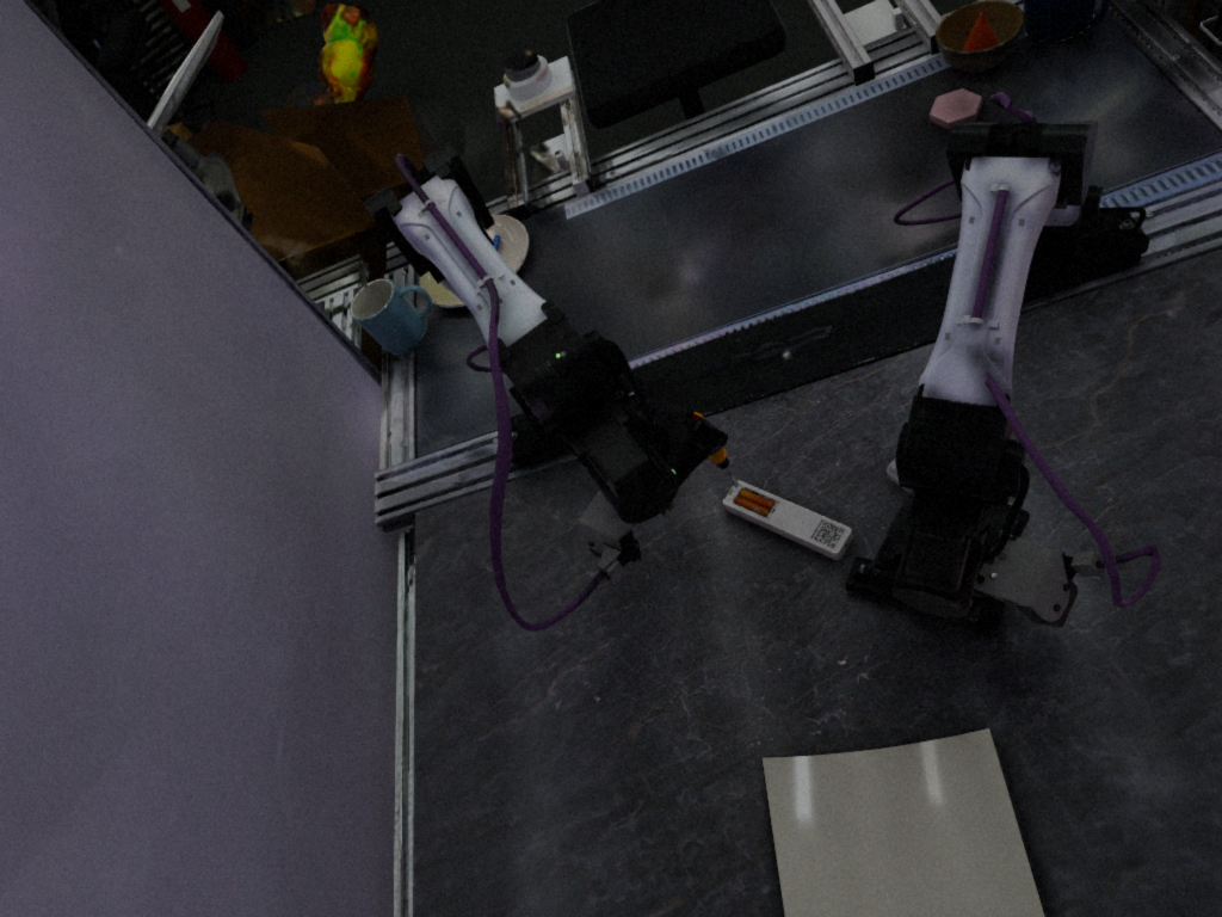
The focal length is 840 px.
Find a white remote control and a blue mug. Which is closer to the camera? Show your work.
White remote control: at (810, 531), depth ≈ 92.5 cm
Blue mug: at (401, 337), depth ≈ 131.7 cm
Depths: 92.5 < 131.7
Closer to the camera: white remote control
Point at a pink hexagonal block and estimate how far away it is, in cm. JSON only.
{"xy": [943, 114], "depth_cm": 118.4}
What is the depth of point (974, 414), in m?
0.597
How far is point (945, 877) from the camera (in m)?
0.725
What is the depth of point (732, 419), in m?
1.064
